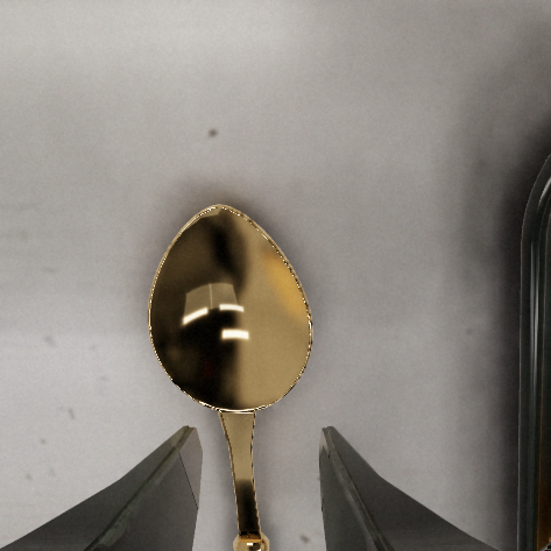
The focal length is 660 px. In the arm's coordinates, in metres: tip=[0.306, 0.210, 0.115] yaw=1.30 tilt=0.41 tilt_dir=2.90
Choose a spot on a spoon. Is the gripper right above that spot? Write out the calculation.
Spoon: pixel (224, 355)
Spot straight below the gripper: (261, 340)
Error right in the picture ~ -0.010 m
Error up in the picture ~ -0.005 m
Picture right, in the arm's axes = (cos(yaw), sin(yaw)) = (cos(1.30), sin(1.30)) = (0.267, 0.964)
Picture up, in the arm's axes = (-sin(yaw), cos(yaw)) = (-0.964, 0.267)
Move = error right * picture right + error up * picture up = -0.010 * (0.267, 0.964) + (-0.005) * (-0.964, 0.267) = (0.002, -0.011) m
New position = tip + move = (0.306, 0.210) + (0.002, -0.011) = (0.308, 0.199) m
Length of the move = sqrt(0.002**2 + (-0.011)**2) = 0.011 m
Lined up (within 0.02 m)? 0.011 < 0.02, so yes
